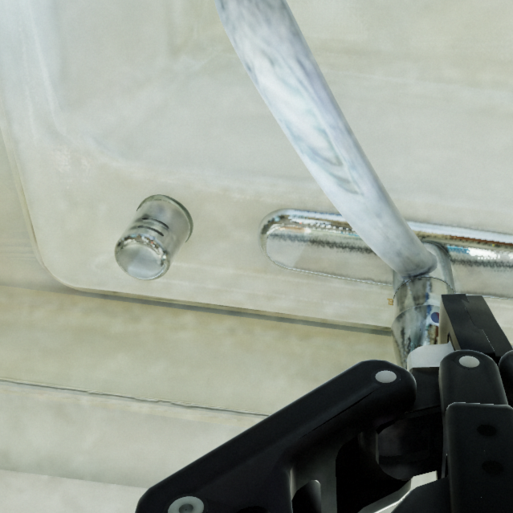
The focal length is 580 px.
Q1. The shiny cylinder — how wide is it in reality? Give it in cm.
A1. 4.1

Q2. Which of the two, the shiny cylinder or the faucet spout, is further from the camera?
A2. shiny cylinder

Q3. How long is the shiny cylinder in actual size? Give it in cm.
A3. 6.8

